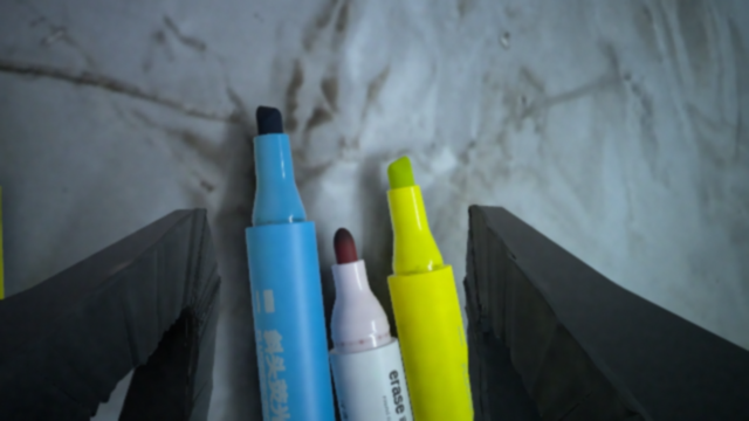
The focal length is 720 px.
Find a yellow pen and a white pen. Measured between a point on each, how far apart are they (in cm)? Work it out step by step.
Yellow pen: pixel (451, 394), depth ≈ 15.7 cm
White pen: pixel (365, 328), depth ≈ 15.3 cm
Difference across the image ≈ 2.4 cm
Depth difference = 15.7 − 15.3 = 0.4 cm
Distance = √(difference across the image² + depth difference²) = √(2.4² + 0.4²) = 2.4 cm
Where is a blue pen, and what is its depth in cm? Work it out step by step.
Pixel: (270, 264)
Edges: (249, 267), (318, 261)
Size in pixels = √((318 − 249)² + (267 − 261)²) = 69 px
True size ≈ 1.5 cm
Depth = focal length × true size ÷ size in pixels = 720 × 1.5 ÷ 69 = 15.7 cm
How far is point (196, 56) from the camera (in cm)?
16.0
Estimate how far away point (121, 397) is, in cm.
15.1
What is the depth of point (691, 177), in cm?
19.9
